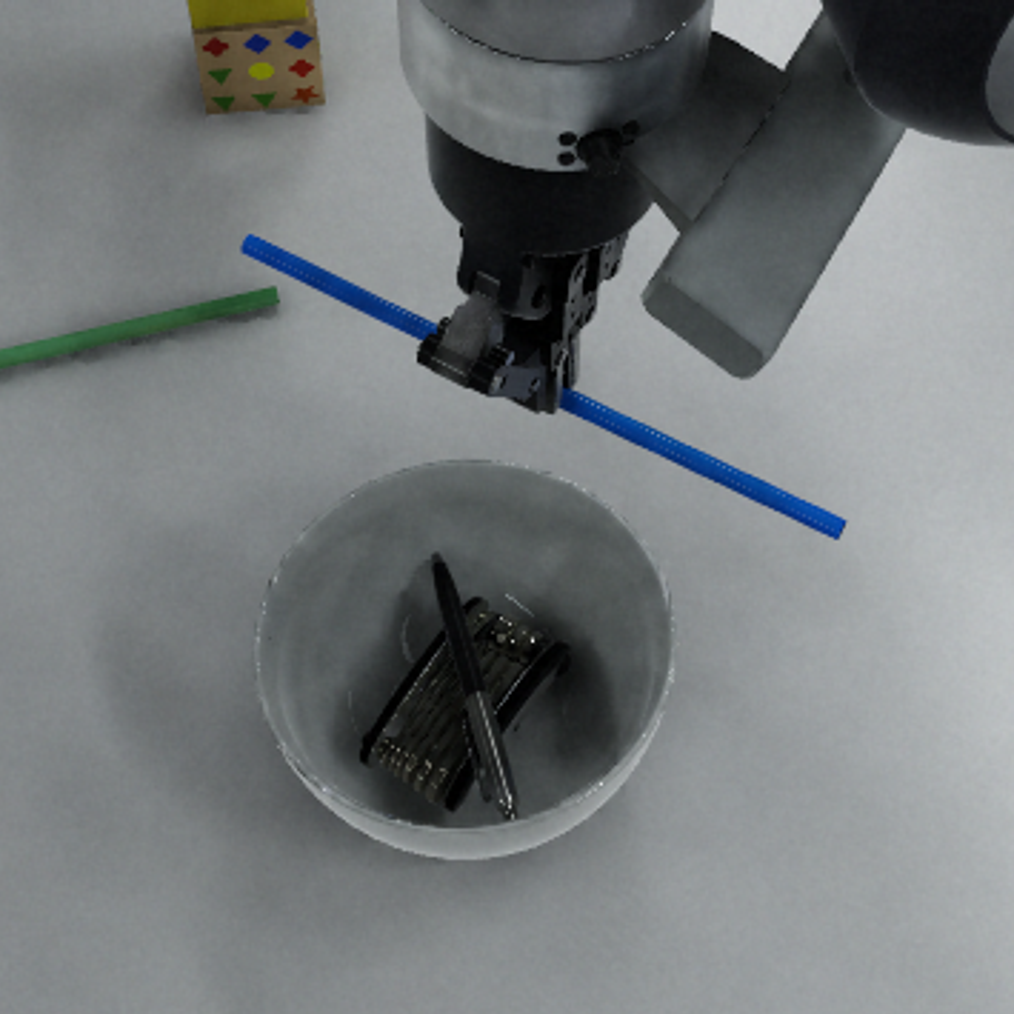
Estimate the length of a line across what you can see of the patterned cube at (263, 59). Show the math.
Actual span ≈ 5.3 cm
Endpoints: (200, 69), (319, 52)
Apparent span = √((319 - 200)² + (69 - 52)²) = 120 px
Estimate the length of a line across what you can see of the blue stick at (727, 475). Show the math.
Actual span ≈ 11.3 cm
Endpoints: (562, 397), (842, 530)
Apparent span = √((842 - 562)² + (530 - 397)²) = 310 px
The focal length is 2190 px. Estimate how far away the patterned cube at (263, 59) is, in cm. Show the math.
Depth = focal length × actual span / apparent span = 2190 × 5.3 / 120 = 96.7 cm
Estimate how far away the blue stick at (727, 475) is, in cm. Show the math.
Depth = focal length × actual span / apparent span = 2190 × 11.3 / 310 = 79.8 cm
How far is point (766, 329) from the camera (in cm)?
61.5
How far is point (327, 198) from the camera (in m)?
0.981
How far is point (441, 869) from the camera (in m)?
0.835
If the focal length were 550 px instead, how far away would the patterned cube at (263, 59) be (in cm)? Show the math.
Depth = focal length × actual span / apparent span = 550 × 5.3 / 120 = 24.3 cm
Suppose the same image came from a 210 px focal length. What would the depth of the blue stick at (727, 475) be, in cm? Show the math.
Depth = focal length × actual span / apparent span = 210 × 11.3 / 310 = 7.7 cm
